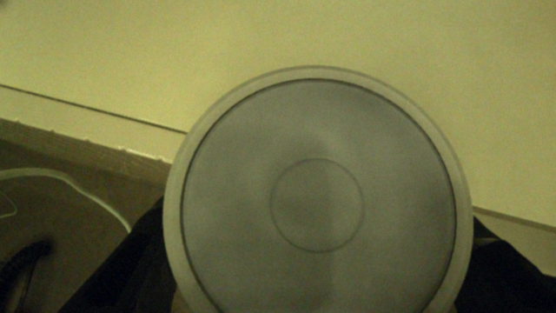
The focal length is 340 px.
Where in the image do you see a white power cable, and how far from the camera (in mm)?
[23, 173], 315 mm

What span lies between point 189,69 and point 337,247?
0.480ft

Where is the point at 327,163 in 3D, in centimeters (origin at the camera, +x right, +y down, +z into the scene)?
(1.2, 0.2, 8.1)

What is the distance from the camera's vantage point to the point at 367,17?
0.193m

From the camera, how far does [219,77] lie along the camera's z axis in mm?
187

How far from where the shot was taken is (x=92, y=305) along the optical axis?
0.076 m

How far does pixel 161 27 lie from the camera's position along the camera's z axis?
19.5 cm

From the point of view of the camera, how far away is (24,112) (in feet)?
0.611

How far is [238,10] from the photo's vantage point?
0.197m

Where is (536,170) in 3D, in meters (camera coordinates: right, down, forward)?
(0.132, 0.007, 0.171)

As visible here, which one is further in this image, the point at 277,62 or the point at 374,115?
the point at 277,62

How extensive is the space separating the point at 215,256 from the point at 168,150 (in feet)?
0.378

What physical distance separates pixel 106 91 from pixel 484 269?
0.191 m

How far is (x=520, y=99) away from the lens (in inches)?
7.07

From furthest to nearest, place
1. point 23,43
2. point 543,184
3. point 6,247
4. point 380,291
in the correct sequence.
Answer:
1. point 6,247
2. point 23,43
3. point 543,184
4. point 380,291

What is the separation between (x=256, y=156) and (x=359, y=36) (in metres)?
0.139

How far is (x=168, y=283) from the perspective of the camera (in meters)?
0.091
